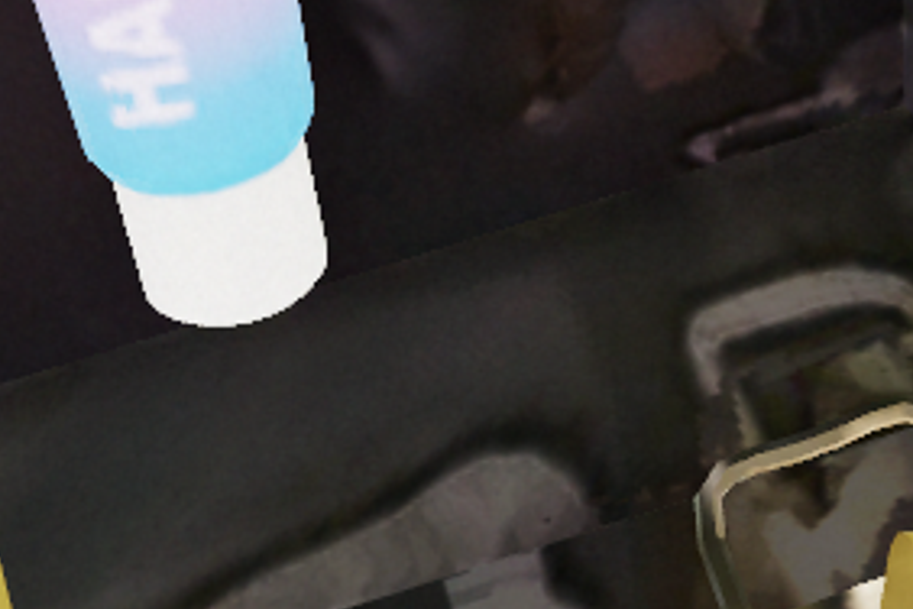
Query: Is point <788, 85> leftward or rightward of the gripper?
Result: Right.
Query: Left or right of the gripper: point <678, 192>?
Result: Right.
Query: How far must I push the gripper forward so the fingertips line up with point <678, 192>?
Result: About 0.126m.
